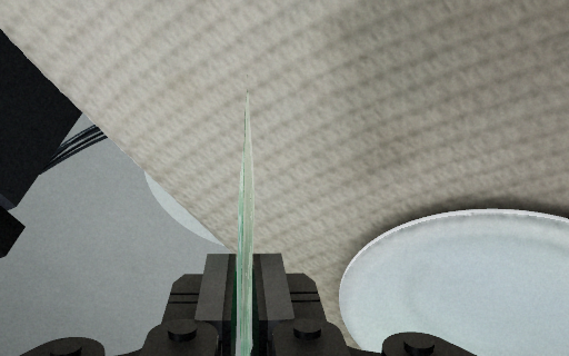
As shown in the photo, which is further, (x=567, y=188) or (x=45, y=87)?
(x=45, y=87)

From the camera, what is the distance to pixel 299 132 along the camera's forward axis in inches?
12.02

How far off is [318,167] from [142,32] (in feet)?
0.333

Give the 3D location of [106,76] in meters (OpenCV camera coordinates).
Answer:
(-0.083, -0.047, 0.308)

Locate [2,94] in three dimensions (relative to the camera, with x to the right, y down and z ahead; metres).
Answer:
(-0.176, -0.053, 0.416)

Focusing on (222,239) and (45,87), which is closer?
(222,239)

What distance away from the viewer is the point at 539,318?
0.350 metres

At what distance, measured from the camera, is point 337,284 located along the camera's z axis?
37.9 centimetres

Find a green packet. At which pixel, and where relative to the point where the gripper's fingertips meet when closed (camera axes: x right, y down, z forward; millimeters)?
[247,220], offset (0, -19, 6)

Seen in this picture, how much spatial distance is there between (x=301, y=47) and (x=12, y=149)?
226 mm

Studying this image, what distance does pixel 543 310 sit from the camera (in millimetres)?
345

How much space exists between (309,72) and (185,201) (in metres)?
0.116

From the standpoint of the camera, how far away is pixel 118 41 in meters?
0.292

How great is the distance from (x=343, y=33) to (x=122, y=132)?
129mm

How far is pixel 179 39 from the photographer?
11.17 inches

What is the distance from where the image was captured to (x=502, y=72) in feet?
0.850

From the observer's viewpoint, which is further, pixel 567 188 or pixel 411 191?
pixel 411 191

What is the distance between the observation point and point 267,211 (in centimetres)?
34.9
